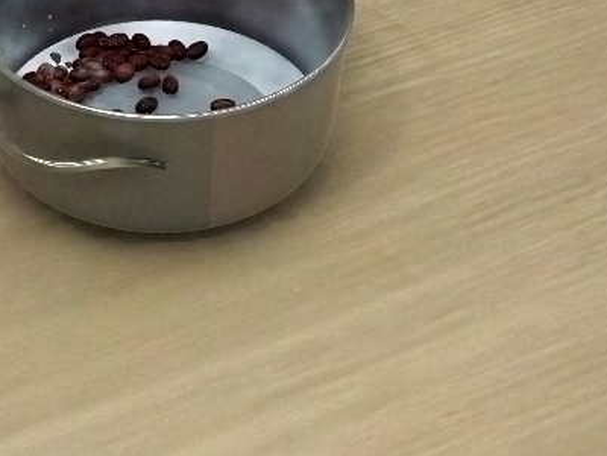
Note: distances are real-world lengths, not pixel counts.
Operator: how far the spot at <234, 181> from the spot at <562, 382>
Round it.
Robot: 11 centimetres
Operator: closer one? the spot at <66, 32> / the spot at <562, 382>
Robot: the spot at <562, 382>
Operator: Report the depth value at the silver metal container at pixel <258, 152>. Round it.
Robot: 57 centimetres
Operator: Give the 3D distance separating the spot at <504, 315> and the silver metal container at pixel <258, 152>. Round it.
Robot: 9 centimetres
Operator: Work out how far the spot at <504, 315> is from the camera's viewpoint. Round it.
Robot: 57 centimetres
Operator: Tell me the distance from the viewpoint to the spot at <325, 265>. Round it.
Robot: 58 centimetres
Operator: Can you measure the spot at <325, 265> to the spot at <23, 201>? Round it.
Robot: 10 centimetres
